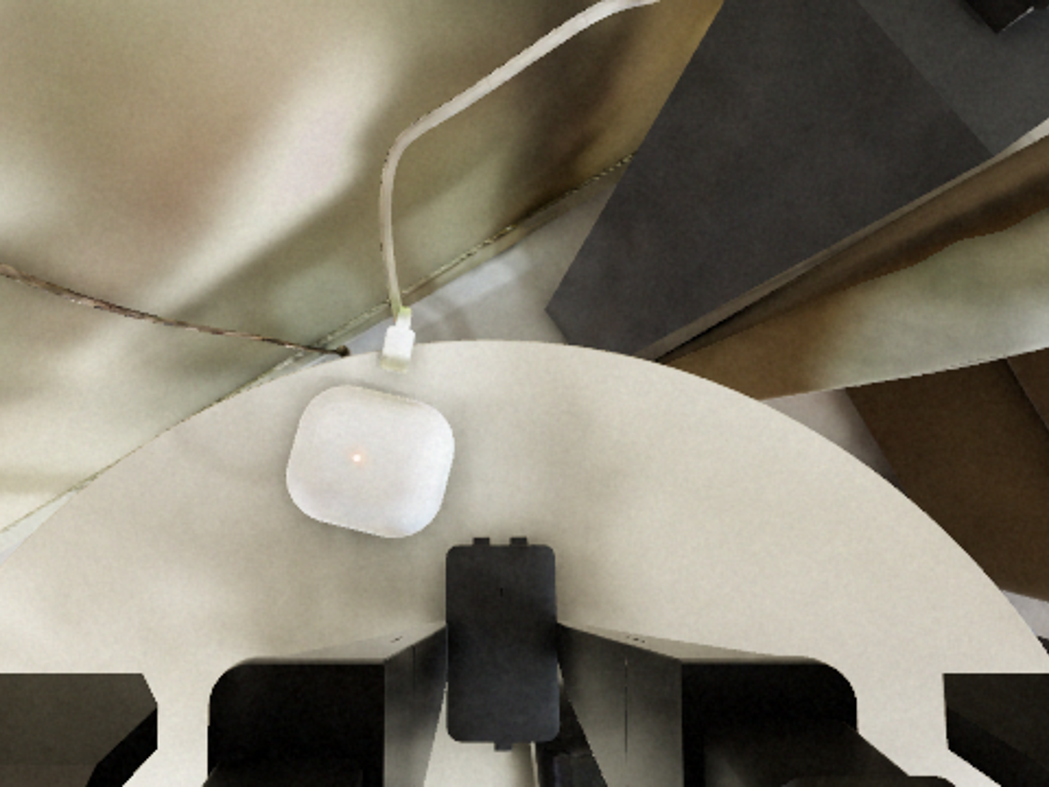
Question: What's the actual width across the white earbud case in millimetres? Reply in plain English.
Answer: Maybe 51 mm.

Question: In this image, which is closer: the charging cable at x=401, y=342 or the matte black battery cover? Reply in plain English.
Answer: Pretty sure it's the matte black battery cover.

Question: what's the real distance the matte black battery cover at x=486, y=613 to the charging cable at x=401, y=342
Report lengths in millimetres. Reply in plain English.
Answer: Around 96 mm.

